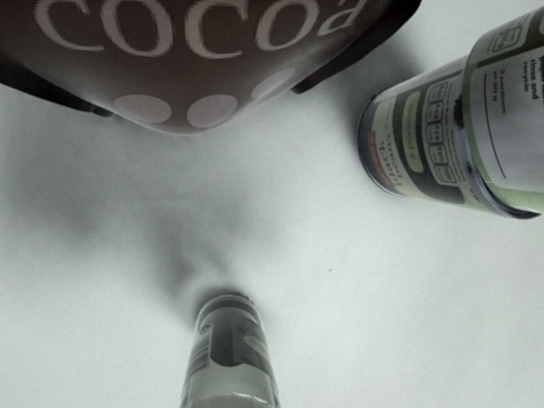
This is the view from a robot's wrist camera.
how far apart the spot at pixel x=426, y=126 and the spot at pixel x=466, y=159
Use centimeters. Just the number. 2.7
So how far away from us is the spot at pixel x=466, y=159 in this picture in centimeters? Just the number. 11.0
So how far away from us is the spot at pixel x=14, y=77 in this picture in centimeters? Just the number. 8.7
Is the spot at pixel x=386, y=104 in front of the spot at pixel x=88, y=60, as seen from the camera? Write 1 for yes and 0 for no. 0
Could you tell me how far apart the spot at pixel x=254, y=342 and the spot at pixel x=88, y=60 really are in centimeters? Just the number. 13.9
